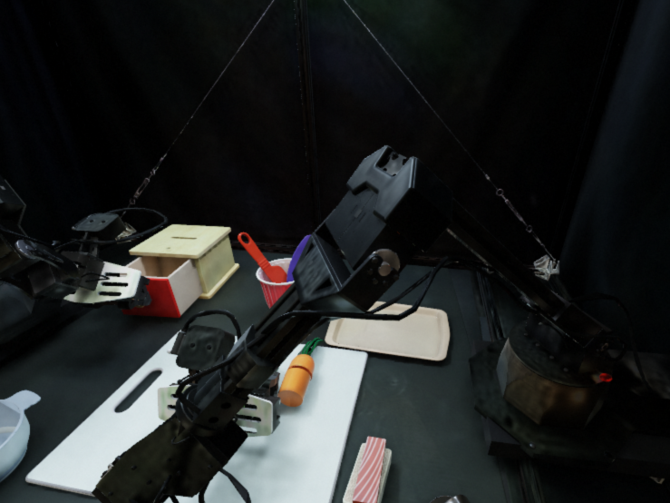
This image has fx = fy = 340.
1. From the camera, how far is point (259, 181)?
910 millimetres
2. From the camera, how far is the wooden box near (200, 256)?
737 millimetres
3. From the camera, how far is the red utensil near (279, 275)?
681 millimetres
4. From the camera, how far is the toy sushi near (366, 472)?
370 millimetres
